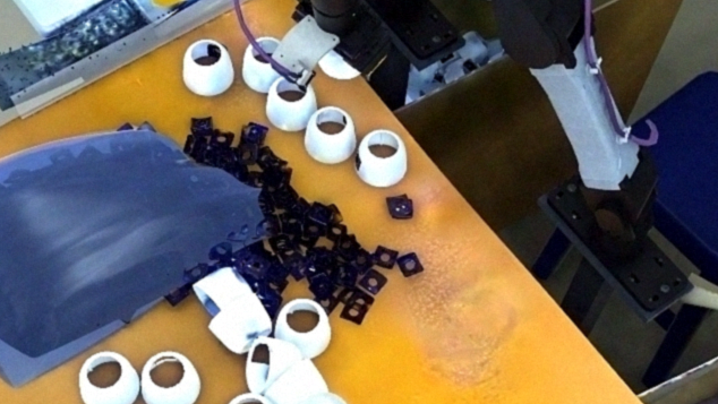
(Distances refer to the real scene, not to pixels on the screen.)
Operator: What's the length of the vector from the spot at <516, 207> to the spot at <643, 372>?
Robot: 0.40 m
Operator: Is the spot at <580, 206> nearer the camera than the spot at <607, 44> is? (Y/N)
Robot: Y
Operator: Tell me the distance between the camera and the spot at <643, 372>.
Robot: 2.14 m
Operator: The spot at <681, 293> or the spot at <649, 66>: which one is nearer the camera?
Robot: the spot at <681, 293>
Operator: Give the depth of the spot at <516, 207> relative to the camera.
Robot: 2.24 m
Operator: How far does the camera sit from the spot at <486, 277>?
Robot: 1.43 m
